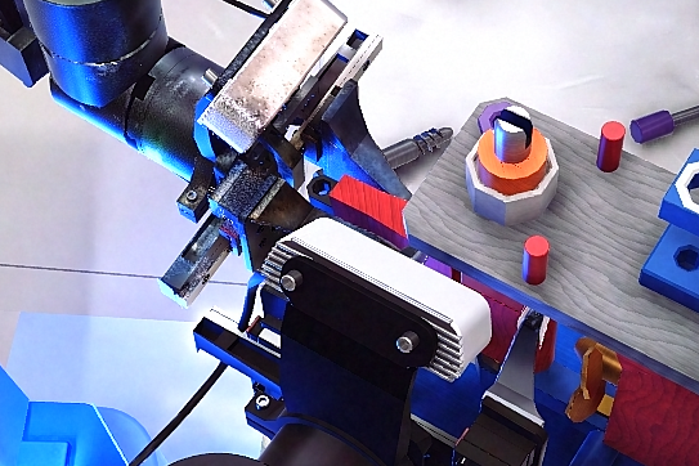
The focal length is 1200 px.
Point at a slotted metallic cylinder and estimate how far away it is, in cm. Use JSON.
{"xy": [509, 126], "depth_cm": 43.4}
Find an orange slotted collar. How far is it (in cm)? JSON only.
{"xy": [507, 173], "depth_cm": 44.7}
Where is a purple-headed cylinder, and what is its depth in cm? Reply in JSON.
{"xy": [650, 128], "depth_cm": 69.1}
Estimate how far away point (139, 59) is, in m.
0.558
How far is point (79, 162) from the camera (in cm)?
164.7
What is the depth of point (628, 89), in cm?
72.2
